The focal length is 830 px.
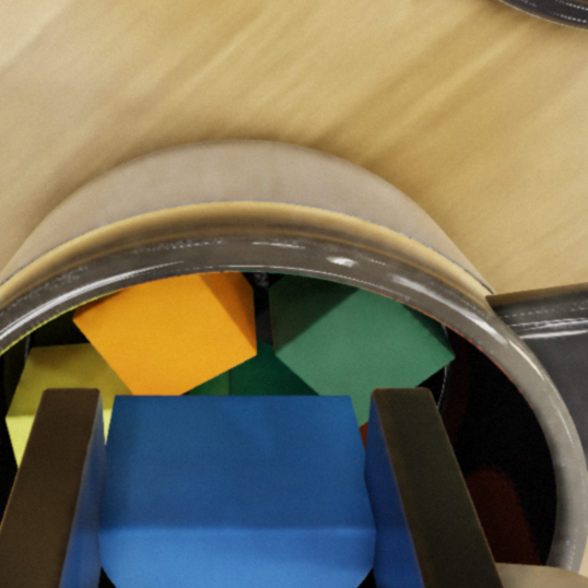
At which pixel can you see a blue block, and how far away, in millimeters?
(234, 532), 105 millimeters

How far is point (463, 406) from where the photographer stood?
7.99 inches

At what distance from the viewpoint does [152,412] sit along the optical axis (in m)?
0.125

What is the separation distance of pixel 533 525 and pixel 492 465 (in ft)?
0.067

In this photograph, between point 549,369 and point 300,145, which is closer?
point 549,369

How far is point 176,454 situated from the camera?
0.117m

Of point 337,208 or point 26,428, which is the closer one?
point 337,208

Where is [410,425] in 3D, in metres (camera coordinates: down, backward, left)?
(0.015, -0.101, -0.013)

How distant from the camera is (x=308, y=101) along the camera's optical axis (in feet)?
0.562

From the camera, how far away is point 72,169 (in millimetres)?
175

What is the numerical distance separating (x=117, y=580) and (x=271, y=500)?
0.071 ft

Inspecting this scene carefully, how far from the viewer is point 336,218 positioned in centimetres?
13.6

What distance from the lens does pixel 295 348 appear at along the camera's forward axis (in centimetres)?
16.4

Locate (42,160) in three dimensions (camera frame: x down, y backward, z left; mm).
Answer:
(-29, -173, 54)

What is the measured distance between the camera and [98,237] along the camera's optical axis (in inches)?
5.22

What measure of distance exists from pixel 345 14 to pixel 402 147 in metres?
0.031

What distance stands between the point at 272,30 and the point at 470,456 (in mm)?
106

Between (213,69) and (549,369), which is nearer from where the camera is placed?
(549,369)
